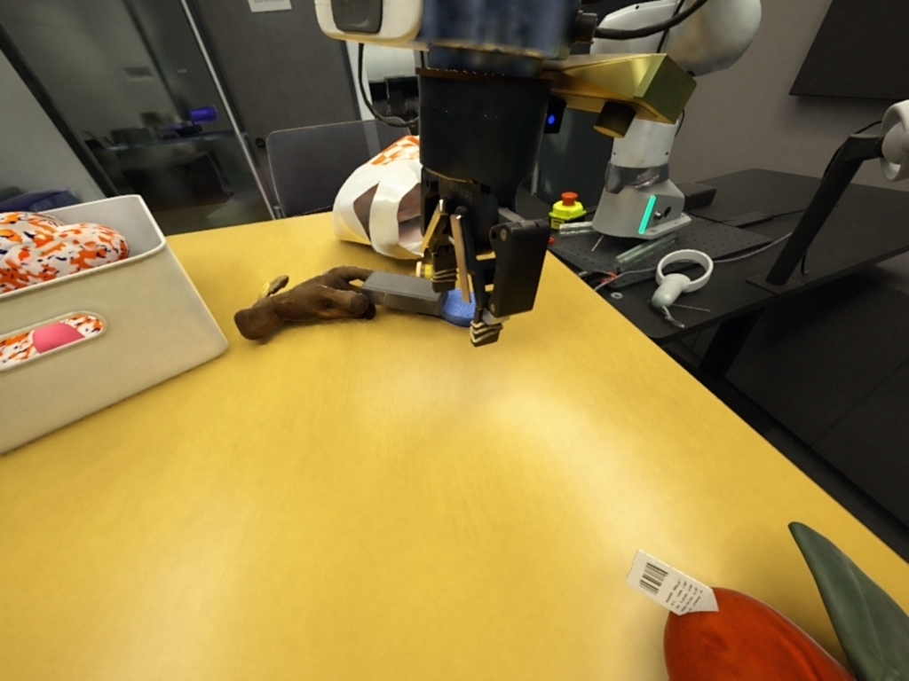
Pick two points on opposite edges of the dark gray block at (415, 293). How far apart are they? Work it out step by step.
Actual size ≈ 12.9 cm
Edge pixels: (363, 284), (447, 299)
Size in pixels = √((447 − 363)² + (299 − 284)²) = 85 px
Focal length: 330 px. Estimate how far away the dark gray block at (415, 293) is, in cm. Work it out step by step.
Depth = focal length × actual size ÷ size in pixels = 330 × 12.9 ÷ 85 = 50.1 cm
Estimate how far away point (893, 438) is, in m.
1.054
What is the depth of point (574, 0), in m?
0.149
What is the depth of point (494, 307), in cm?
20.8
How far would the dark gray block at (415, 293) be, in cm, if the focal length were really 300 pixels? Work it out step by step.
Depth = focal length × actual size ÷ size in pixels = 300 × 12.9 ÷ 85 = 45.5 cm
